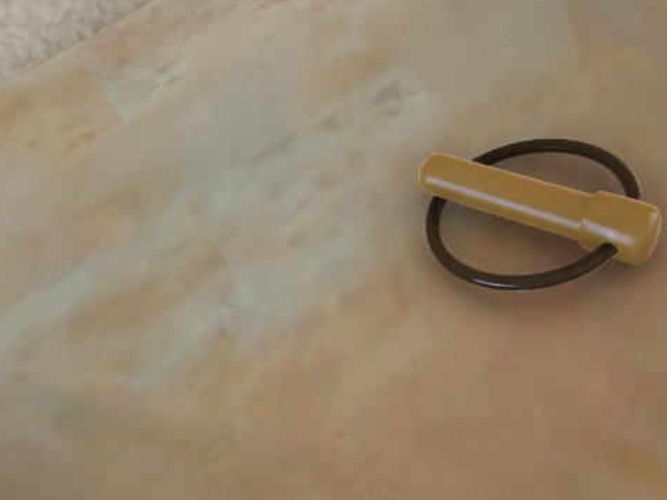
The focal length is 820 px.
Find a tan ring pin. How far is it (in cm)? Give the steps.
Pixel: (635, 240)
Opposite edges: (425, 230), (642, 198)
Span in pixels = sqrt((642 - 425)**2 + (230 - 198)**2) = 219 px
Physical span ~ 4.8 cm
Depth = focal length * physical span / span in pixels = 820 * 4.8 / 219 = 18.0 cm
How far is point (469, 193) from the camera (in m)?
0.191
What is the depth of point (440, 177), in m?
0.195
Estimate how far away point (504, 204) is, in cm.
18.7
